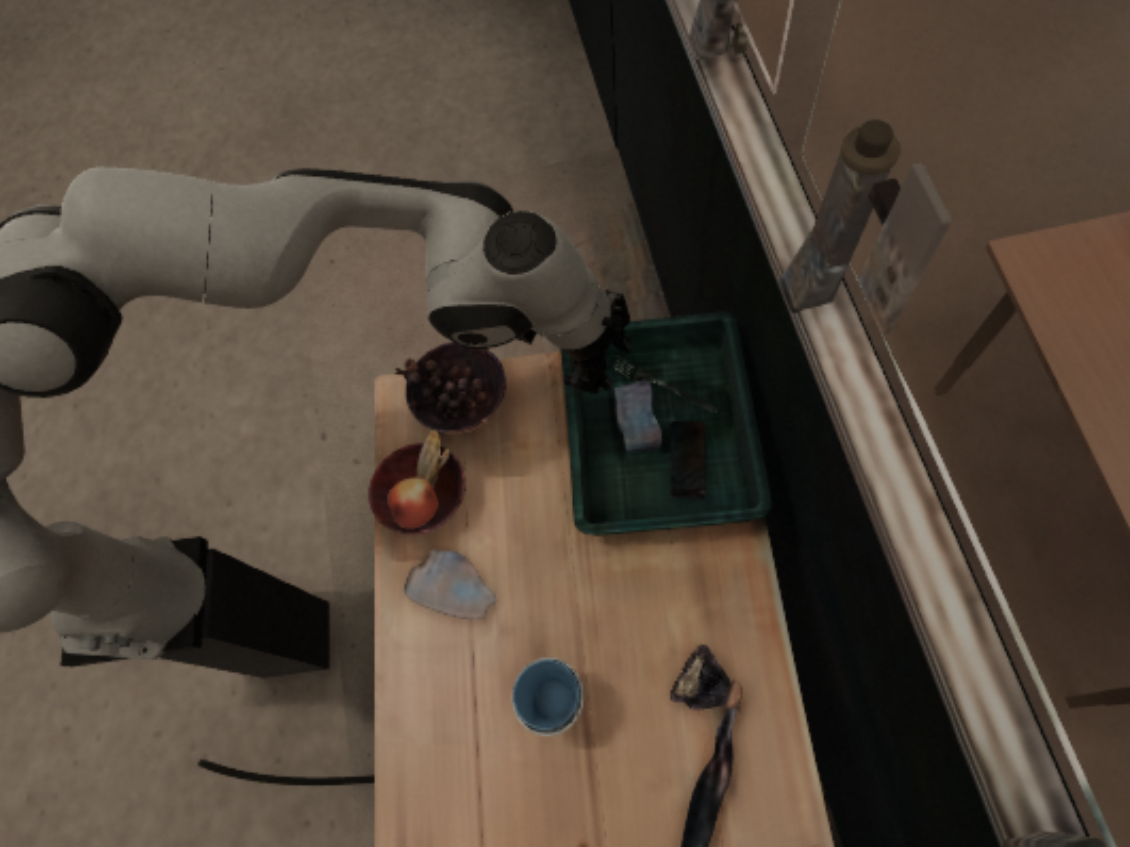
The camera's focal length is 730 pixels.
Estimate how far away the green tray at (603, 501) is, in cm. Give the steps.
True span ~ 27.4 cm
Edges: (568, 434), (755, 414)
Apparent span = sqrt((755 - 568)**2 + (434 - 414)**2) = 188 px
Distance from the camera = focal length * true span / apparent span = 730 * 27.4 / 188 = 106.4 cm
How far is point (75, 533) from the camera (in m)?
0.882
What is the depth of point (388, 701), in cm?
103.6
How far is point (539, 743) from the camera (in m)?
0.998
